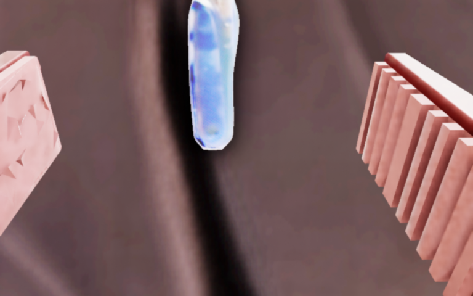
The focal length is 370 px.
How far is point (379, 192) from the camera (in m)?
0.197
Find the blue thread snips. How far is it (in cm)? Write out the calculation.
Pixel: (217, 63)
Endpoints: (189, 74), (233, 74)
Size in pixels = 233 − 189 = 44 px
Actual size ≈ 2.3 cm
Depth = focal length × actual size / size in pixels = 370 × 2.3 / 44 = 19.3 cm
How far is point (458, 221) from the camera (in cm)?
4.7
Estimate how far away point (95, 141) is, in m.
0.194
